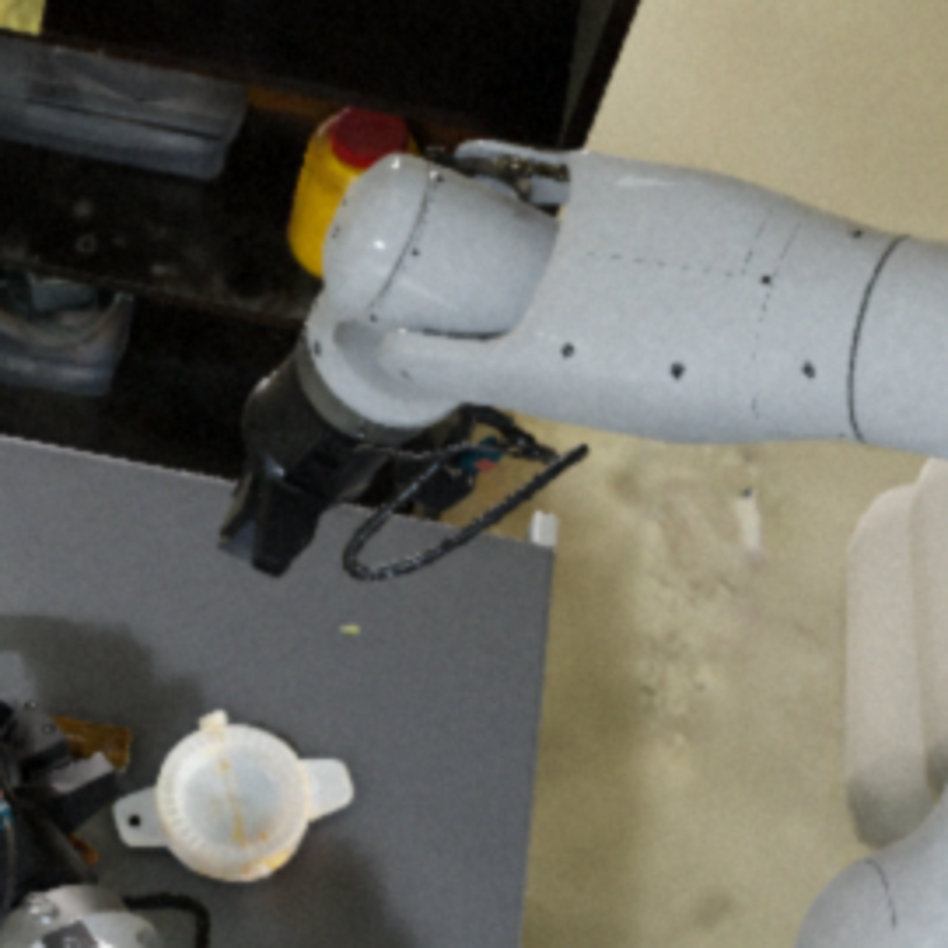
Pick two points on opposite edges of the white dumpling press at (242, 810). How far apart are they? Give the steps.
Physical size ≈ 9.1 cm
Edges: (177, 745), (288, 856)
Apparent size = √((288 - 177)² + (856 - 745)²) = 157 px
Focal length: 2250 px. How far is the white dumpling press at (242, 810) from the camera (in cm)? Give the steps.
Depth = focal length · physical size / apparent size = 2250 · 9.1 / 157 = 130.4 cm
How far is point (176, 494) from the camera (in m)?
1.409
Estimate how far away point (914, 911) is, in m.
0.907
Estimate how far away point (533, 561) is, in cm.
141.5
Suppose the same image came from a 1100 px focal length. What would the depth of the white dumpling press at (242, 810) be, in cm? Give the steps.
Depth = focal length · physical size / apparent size = 1100 · 9.1 / 157 = 63.8 cm
